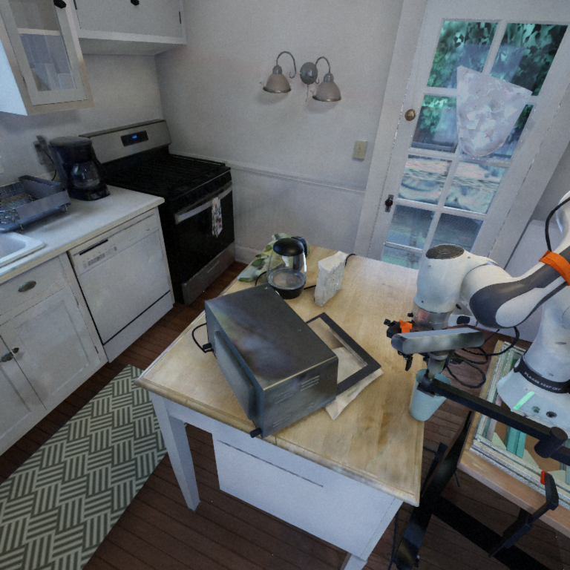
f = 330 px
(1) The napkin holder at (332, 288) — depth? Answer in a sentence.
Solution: The estimated depth of the napkin holder at (332, 288) from the camera is 1.27 meters.
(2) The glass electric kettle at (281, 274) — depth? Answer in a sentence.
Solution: The estimated depth of the glass electric kettle at (281, 274) from the camera is 1.22 meters.
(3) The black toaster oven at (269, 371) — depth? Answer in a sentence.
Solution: The estimated depth of the black toaster oven at (269, 371) from the camera is 0.74 meters.
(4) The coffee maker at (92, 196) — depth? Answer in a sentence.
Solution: The estimated depth of the coffee maker at (92, 196) from the camera is 1.94 meters.
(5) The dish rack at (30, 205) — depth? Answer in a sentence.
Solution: The estimated depth of the dish rack at (30, 205) from the camera is 1.60 meters.
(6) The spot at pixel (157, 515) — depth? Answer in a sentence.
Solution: The estimated depth of the spot at pixel (157, 515) from the camera is 1.46 meters.
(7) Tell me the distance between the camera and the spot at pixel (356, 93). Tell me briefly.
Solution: The spot at pixel (356, 93) sits 2.11 meters from the camera.
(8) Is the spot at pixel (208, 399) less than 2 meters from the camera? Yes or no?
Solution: Yes
